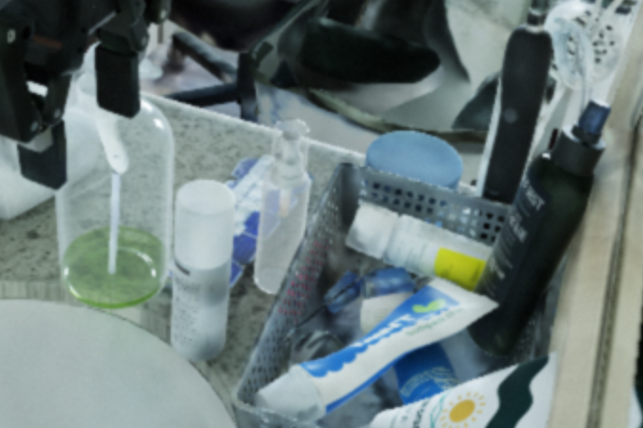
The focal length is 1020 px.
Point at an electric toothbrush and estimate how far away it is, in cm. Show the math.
Pixel: (530, 63)
Edge pixels: (493, 110), (538, 119)
Size in pixels = √((538 − 493)² + (119 − 110)²) = 46 px
True size ≈ 2.9 cm
Distance = focal length × true size / size in pixels = 1020 × 2.9 / 46 = 64.3 cm
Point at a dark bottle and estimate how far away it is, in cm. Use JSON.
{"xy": [514, 258], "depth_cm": 61.3}
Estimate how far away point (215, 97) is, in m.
2.226
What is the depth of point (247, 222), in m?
0.714
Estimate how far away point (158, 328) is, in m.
0.665
